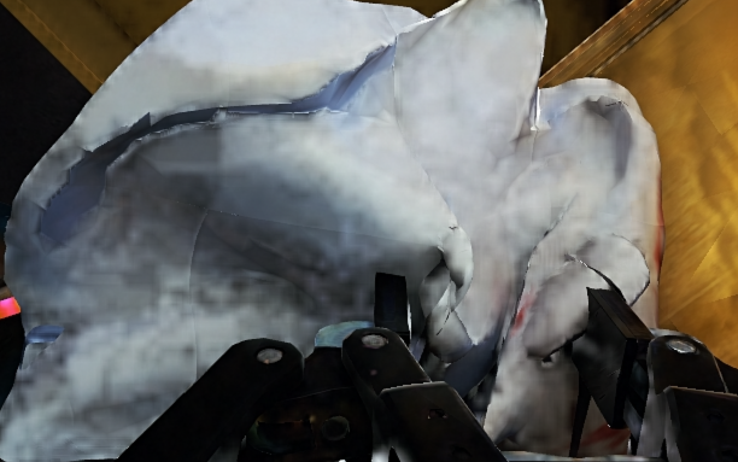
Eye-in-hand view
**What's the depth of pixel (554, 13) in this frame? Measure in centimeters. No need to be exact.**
47 cm

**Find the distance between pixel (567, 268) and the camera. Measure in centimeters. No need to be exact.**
16 cm

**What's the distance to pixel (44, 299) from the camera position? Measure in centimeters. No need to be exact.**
19 cm

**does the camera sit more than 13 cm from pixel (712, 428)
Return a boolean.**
false

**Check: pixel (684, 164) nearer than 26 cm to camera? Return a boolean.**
false

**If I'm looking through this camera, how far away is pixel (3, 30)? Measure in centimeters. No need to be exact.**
105 cm

